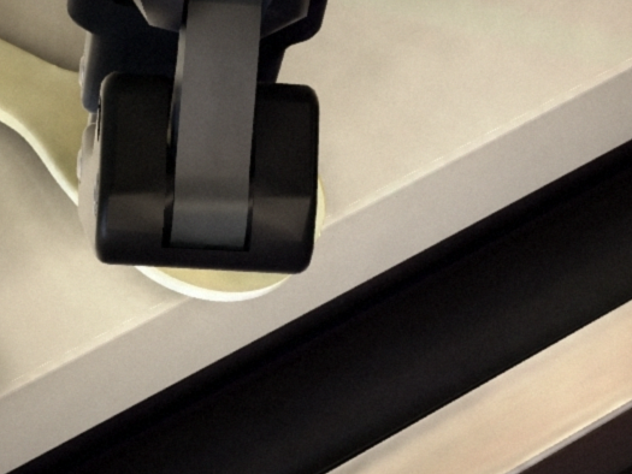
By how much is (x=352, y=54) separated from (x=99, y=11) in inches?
4.19

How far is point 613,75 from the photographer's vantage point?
47.4cm

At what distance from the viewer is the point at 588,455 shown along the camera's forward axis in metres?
0.526

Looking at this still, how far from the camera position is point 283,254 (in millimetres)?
330

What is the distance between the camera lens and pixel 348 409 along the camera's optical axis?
496 mm

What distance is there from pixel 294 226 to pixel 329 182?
12.7 cm

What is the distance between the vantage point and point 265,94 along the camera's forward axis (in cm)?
33.3

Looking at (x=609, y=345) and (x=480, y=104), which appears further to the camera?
(x=609, y=345)

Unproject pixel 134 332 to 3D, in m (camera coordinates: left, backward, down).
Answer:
(0.030, -0.442, 0.016)

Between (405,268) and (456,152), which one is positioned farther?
(405,268)

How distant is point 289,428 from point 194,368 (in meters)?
0.024

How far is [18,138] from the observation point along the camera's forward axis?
45.0 centimetres

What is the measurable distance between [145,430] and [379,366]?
0.046 m

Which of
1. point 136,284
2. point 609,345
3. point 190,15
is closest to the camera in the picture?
point 190,15

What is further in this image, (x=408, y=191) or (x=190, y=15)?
(x=408, y=191)

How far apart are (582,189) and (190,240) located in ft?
0.675

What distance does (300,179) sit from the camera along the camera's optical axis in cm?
32.9

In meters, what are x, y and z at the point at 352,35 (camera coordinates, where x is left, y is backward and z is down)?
(-0.006, -0.468, -0.035)

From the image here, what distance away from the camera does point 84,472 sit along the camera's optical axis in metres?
0.483

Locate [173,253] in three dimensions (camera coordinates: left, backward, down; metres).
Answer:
(0.017, -0.329, 0.002)

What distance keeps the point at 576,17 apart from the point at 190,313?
0.289 feet

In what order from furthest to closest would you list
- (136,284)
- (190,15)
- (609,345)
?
(609,345) > (136,284) > (190,15)

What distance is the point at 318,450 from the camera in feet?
1.614
